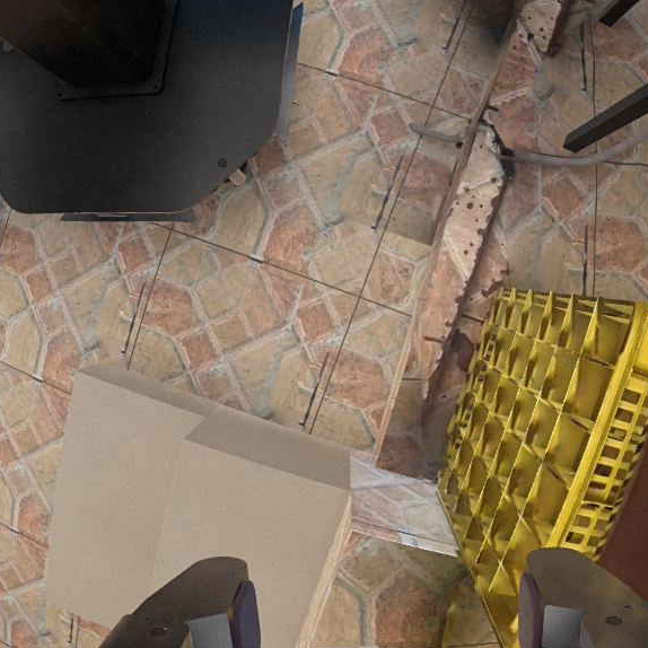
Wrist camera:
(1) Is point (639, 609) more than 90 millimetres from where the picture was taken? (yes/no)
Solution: Yes
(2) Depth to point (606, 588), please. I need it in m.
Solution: 0.132
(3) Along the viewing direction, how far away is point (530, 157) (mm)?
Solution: 793
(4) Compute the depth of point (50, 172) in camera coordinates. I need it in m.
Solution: 0.729
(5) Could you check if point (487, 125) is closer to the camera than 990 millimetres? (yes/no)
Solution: Yes
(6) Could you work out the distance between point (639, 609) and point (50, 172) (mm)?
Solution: 849
